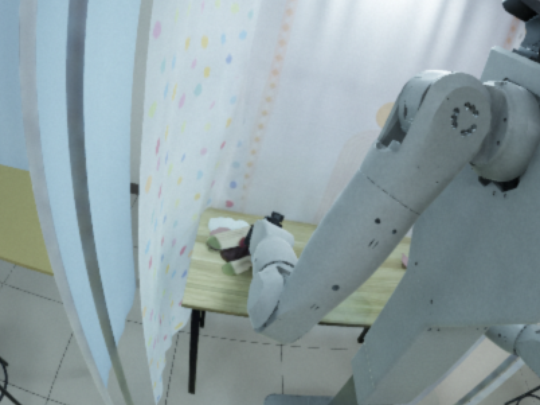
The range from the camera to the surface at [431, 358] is 27.1 inches.
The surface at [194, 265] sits 45.0 inches from the camera.
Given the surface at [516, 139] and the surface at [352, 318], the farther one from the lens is the surface at [352, 318].
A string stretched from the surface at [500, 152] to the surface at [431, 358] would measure 19.9 inches.
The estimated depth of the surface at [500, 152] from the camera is 16.3 inches.
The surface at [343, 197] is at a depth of 19.2 inches.
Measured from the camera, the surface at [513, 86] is 16.1 inches away.
